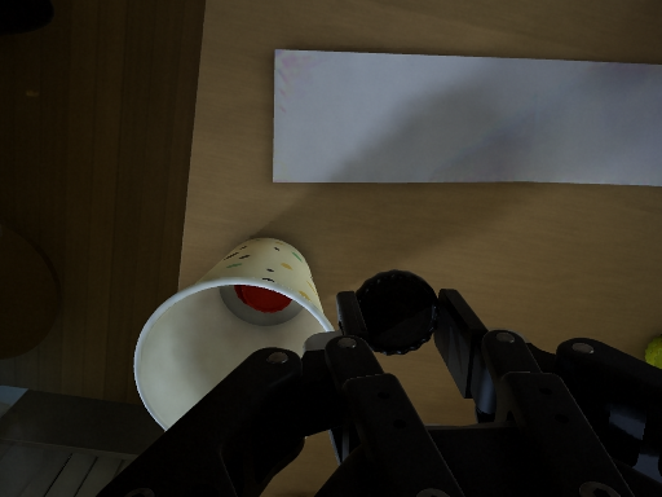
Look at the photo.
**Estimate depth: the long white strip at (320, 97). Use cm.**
27.5 cm

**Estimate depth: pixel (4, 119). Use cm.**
96.9 cm

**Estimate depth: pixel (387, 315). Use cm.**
16.9 cm

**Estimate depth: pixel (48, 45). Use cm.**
93.0 cm

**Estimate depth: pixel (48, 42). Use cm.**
92.8 cm

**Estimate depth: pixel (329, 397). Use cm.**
12.0 cm

